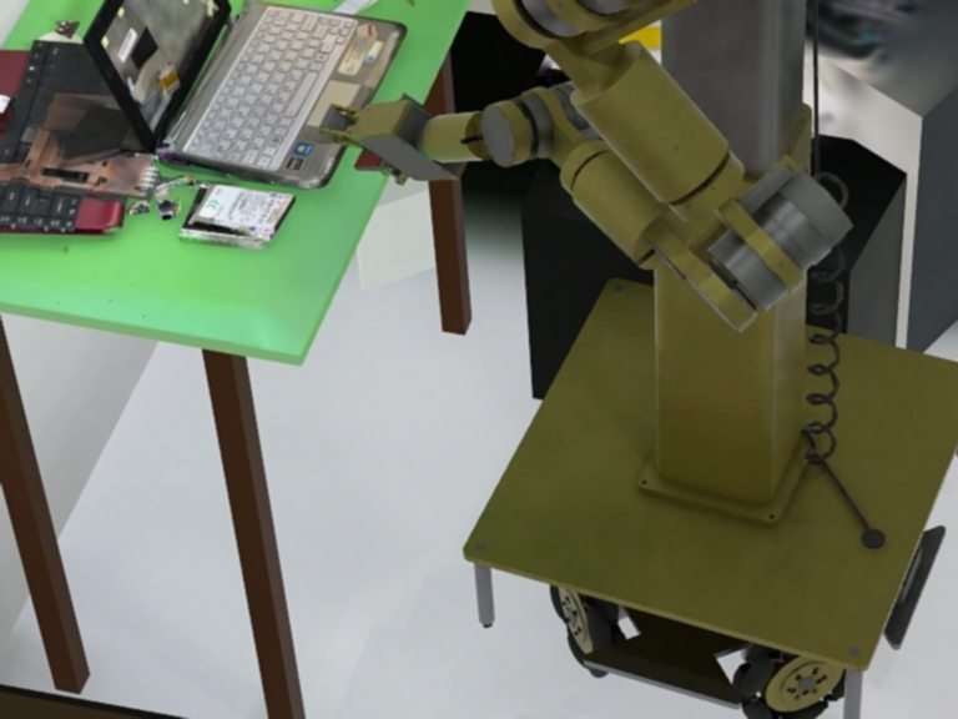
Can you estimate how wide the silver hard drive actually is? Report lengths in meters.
Approx. 0.11 m
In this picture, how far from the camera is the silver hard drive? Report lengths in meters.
Approx. 3.09 m
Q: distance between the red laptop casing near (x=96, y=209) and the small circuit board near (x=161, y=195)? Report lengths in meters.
Approx. 0.08 m
